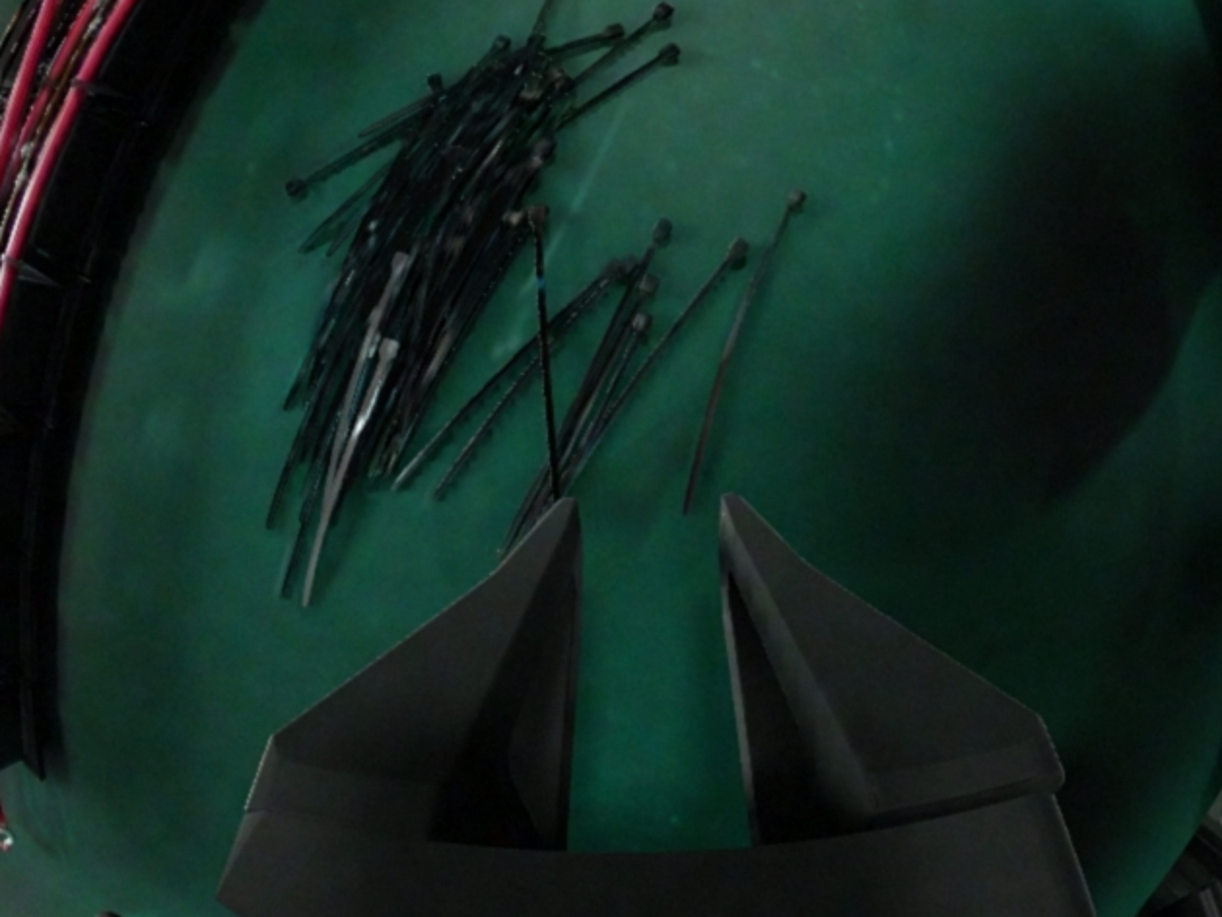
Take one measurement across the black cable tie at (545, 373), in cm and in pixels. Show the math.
Physical span ≈ 7.0 cm
Edge pixels: (536, 206), (552, 499)
Apparent span = √((552 - 536)² + (499 - 206)²) = 293 px
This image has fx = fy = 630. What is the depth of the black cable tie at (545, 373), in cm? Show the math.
Depth = focal length × physical span / apparent span = 630 × 7.0 / 293 = 15.1 cm
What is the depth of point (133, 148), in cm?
13.5
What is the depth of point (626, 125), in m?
0.147
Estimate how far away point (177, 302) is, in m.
0.149
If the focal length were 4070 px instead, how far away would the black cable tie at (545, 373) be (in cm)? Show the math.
Depth = focal length × physical span / apparent span = 4070 × 7.0 / 293 = 97.2 cm
